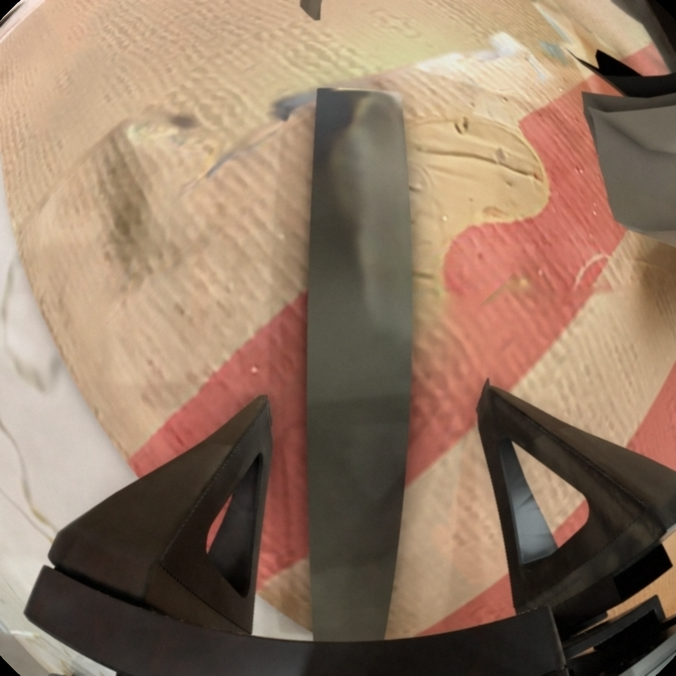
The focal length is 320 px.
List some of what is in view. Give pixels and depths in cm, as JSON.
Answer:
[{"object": "dark bar", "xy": [372, 269], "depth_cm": 10.1}]

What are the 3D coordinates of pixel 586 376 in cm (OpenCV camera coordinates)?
(11.7, 1.8, 11.8)

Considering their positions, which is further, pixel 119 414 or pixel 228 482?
pixel 119 414

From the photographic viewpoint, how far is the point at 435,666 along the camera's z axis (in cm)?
1.9

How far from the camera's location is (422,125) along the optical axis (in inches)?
4.57

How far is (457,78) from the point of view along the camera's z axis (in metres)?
0.116

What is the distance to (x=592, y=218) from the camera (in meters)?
0.118

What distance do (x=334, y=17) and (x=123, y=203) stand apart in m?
0.152

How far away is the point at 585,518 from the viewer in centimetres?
11.9

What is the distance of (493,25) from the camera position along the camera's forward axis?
0.382ft

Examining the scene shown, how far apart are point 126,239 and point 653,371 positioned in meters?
0.281

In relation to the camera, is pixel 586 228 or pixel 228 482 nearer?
pixel 228 482

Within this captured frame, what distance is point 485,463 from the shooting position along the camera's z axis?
0.118 metres

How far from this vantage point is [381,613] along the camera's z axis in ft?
0.336

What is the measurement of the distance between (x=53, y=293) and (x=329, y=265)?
13.9cm

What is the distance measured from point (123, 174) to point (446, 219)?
14.8cm

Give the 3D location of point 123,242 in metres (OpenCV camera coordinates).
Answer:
(-0.094, -0.042, 0.114)

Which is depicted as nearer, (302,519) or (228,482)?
(228,482)
